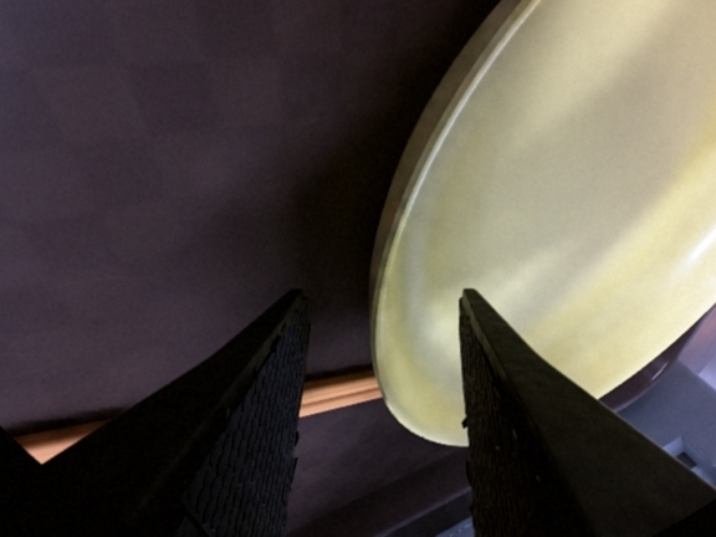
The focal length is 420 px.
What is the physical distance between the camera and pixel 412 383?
134mm

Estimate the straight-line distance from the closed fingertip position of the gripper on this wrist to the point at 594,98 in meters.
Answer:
0.084

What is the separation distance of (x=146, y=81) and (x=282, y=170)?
0.099 ft

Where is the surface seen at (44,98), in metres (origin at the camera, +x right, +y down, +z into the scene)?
(-0.052, -0.029, 0.076)

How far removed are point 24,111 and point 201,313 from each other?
0.181 feet

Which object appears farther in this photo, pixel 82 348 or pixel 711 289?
pixel 711 289

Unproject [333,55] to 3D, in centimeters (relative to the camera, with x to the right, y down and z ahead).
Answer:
(-0.5, -4.4, 8.7)

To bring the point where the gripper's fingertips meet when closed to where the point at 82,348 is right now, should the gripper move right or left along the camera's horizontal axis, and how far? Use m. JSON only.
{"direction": "left", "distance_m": 0.072}

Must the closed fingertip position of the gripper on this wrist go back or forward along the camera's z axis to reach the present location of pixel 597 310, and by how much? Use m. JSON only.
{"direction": "forward", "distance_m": 0.078}

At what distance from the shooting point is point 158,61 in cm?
7.8

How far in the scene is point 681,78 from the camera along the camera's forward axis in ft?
0.394

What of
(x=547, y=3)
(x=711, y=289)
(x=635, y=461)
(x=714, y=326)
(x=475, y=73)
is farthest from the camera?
(x=714, y=326)

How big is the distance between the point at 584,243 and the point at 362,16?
0.116 meters

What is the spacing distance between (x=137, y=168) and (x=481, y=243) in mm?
93

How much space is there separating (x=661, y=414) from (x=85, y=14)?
0.349 metres

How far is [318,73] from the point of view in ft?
0.290

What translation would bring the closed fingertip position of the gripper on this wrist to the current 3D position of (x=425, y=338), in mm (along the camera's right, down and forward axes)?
(17, 15, 37)

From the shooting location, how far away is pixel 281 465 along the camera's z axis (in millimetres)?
84

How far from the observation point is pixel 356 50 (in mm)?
88

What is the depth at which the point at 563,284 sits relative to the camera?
16.1cm

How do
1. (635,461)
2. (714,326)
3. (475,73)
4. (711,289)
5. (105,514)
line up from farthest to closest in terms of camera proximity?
(714,326), (711,289), (475,73), (635,461), (105,514)

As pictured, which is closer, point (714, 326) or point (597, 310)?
point (597, 310)

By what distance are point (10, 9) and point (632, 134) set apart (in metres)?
0.152

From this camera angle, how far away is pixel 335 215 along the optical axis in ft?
0.362

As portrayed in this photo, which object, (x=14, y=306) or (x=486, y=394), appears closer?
(x=486, y=394)

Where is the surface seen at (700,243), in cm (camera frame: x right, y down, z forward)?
(15.4, -1.1, 17.1)

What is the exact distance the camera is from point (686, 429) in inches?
10.09
